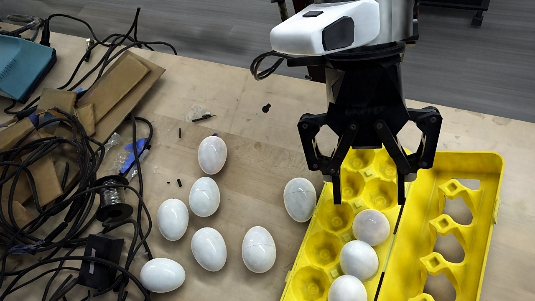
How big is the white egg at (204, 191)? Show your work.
Actual span: about 6.0 cm
Endpoints: (204, 176), (204, 216)
Span in the image = 216 - 176 = 40 px
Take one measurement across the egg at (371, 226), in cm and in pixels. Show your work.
Actual span: about 4.5 cm
Endpoints: (354, 219), (388, 234)
Span in the image = sqrt((388 - 354)^2 + (234 - 219)^2) = 37 px
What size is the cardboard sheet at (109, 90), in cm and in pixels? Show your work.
Actual span: about 12.3 cm
Endpoints: (93, 107), (139, 61)
Span in the image = sqrt((139 - 93)^2 + (107 - 61)^2) = 65 px
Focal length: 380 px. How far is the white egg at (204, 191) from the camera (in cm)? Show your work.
Distance from the camera = focal length * actual span / span in the image = 380 * 6.0 / 40 = 57.0 cm
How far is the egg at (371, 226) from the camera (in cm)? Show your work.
Distance from the camera = focal length * actual span / span in the image = 380 * 4.5 / 37 = 46.2 cm
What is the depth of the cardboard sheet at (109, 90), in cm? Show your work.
Distance from the camera = focal length * actual span / span in the image = 380 * 12.3 / 65 = 71.9 cm
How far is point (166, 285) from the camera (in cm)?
50.4
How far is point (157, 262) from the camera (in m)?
0.514
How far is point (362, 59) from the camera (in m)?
0.332
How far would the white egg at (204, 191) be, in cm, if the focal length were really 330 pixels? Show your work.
Distance from the camera = focal length * actual span / span in the image = 330 * 6.0 / 40 = 49.5 cm
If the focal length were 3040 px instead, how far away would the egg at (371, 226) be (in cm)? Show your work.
Distance from the camera = focal length * actual span / span in the image = 3040 * 4.5 / 37 = 369.7 cm
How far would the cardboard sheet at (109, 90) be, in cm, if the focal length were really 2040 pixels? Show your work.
Distance from the camera = focal length * actual span / span in the image = 2040 * 12.3 / 65 = 386.0 cm
